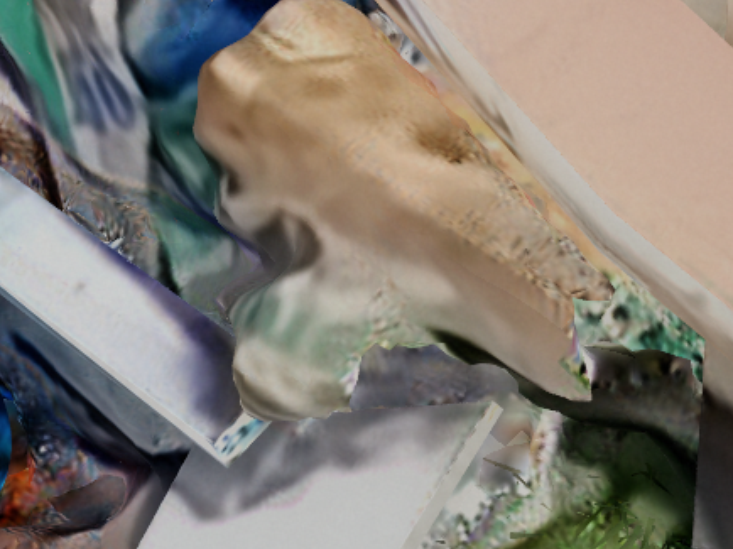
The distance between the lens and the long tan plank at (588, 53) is 1.24 metres.
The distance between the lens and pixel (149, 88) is 1.30 metres.
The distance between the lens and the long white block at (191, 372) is 1.26 metres.
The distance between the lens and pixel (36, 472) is 1.34 metres.
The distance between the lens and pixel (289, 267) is 1.24 metres.
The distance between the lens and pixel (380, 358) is 1.29 metres.
